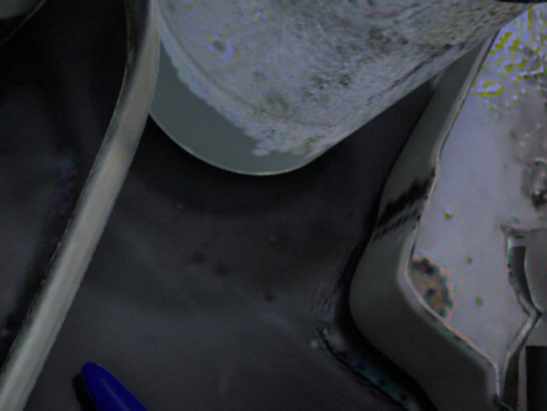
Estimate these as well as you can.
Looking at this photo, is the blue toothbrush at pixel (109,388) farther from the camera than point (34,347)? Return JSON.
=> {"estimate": true}
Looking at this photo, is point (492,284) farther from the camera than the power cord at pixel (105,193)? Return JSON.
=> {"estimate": true}
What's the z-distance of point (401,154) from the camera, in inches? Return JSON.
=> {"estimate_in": 11.2}
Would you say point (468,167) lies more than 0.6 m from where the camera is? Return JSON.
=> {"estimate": false}
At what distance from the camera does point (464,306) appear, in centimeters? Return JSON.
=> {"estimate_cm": 26.1}
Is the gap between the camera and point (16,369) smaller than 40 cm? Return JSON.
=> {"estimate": true}
